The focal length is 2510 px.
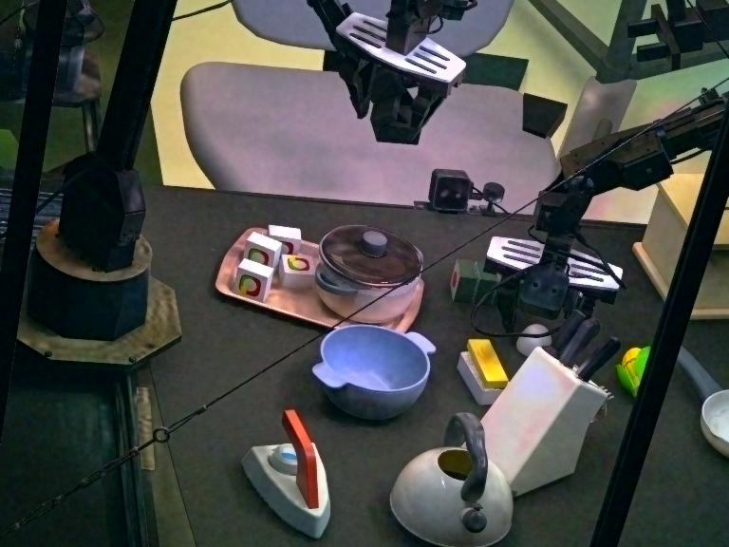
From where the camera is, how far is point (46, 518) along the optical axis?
2.46 m

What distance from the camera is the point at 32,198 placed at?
2.09m

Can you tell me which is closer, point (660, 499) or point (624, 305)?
point (660, 499)

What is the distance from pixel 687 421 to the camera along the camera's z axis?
9.193 feet

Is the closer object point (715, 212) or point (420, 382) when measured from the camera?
point (715, 212)

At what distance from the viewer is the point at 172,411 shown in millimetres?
2638

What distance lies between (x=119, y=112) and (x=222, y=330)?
1.070ft

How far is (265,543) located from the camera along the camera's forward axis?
98.05 inches

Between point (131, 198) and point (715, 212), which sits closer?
point (715, 212)

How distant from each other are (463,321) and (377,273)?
0.14 meters

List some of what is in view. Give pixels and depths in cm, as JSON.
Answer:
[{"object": "white block", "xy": [298, 272], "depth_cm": 285.7}, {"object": "toy knife", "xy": [589, 366], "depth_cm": 258.3}, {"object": "white kettle", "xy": [446, 508], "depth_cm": 250.6}, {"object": "dark pot lid", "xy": [362, 266], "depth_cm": 280.5}]

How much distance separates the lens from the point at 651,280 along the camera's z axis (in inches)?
119.00

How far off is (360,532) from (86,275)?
39.0cm

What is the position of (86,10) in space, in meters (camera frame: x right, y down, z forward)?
(-0.332, -0.314, 3.000)

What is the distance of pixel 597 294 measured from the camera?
2783mm

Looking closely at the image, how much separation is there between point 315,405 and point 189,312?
19.7 centimetres

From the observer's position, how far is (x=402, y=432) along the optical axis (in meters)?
2.68

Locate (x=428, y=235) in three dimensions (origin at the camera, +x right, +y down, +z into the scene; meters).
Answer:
(0.077, -0.045, 3.018)
